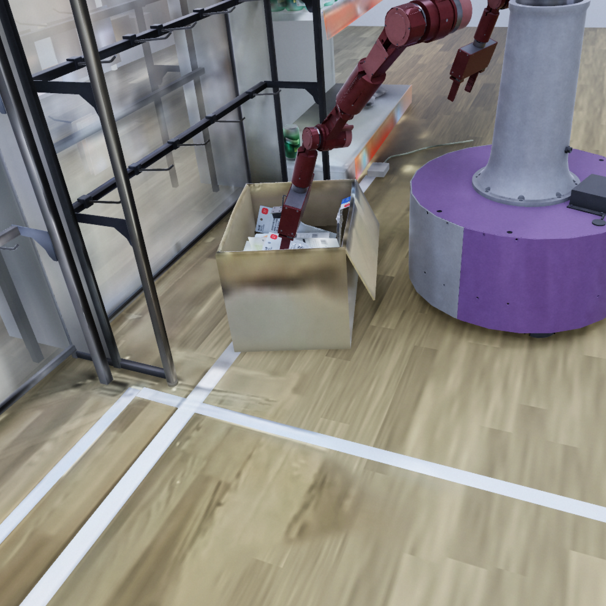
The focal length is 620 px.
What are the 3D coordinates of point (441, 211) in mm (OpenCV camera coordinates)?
(324, -214, 1444)

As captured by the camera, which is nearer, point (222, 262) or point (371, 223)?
point (222, 262)

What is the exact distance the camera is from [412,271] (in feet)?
5.355

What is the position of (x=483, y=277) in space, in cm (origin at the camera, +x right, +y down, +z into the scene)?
(41.1, -5.7, 140.6)

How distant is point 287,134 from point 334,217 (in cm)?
71.7

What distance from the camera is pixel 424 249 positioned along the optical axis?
1519mm

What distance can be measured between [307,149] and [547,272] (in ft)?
1.939

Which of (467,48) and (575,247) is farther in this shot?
(467,48)

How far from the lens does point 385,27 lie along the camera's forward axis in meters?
1.078

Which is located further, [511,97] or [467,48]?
[467,48]

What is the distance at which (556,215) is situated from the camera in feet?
4.535

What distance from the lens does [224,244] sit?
143.7 centimetres

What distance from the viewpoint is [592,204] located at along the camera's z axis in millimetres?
1378

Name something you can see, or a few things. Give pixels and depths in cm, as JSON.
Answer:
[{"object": "brown cardboard box", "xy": [276, 282], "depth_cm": 143.0}]

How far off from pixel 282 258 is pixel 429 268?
0.381 m

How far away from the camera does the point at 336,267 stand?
1.399 metres

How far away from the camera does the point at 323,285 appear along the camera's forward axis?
143.0cm

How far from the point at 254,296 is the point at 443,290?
0.460m
